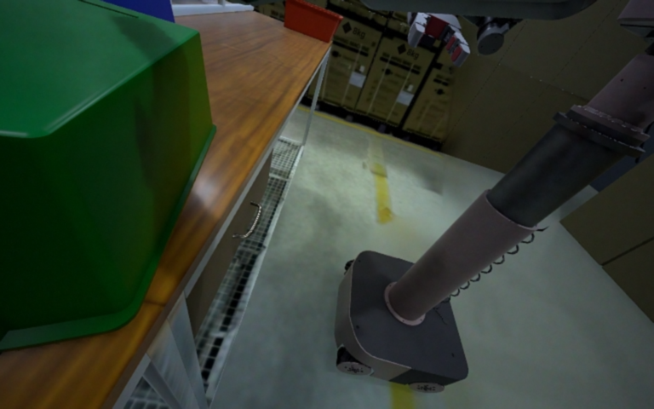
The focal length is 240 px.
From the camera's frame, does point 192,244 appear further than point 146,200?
Yes

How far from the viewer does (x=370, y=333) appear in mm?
895

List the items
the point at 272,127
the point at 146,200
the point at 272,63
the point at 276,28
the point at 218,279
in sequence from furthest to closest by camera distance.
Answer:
the point at 276,28 > the point at 272,63 > the point at 272,127 > the point at 218,279 > the point at 146,200

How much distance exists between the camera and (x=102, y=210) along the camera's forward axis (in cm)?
14.3

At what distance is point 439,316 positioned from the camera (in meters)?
1.039

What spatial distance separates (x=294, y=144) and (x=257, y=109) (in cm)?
153.8

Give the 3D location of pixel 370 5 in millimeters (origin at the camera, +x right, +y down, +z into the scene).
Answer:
(25, -114, 135)

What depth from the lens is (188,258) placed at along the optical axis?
0.227 meters

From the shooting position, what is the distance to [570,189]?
1.714 feet

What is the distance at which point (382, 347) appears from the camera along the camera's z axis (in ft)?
2.858

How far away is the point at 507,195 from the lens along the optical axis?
598 mm

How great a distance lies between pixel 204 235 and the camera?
0.250 meters

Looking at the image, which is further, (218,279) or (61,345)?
(218,279)

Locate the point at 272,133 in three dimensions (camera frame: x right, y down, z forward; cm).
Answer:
(-10.4, -13.5, 44.8)

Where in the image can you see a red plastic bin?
(295,9)

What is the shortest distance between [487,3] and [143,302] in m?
0.285

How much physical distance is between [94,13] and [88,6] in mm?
22

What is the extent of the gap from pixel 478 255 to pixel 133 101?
0.801 m
